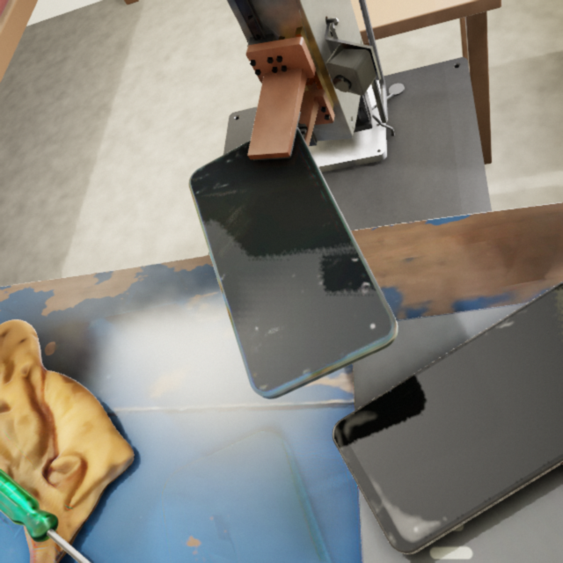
The phone at x=287, y=308 lies at a distance from the green handled screwdriver at x=47, y=522 of about 21.9 cm.
The depth of the phone at x=287, y=308 is 27.9 cm.
The camera's distance to the surface at x=5, y=262 is greater than its distance to the surface at x=491, y=283 by 140.5 cm.
Along the camera's viewing axis, the green handled screwdriver at x=47, y=522 is 34.5 cm out.
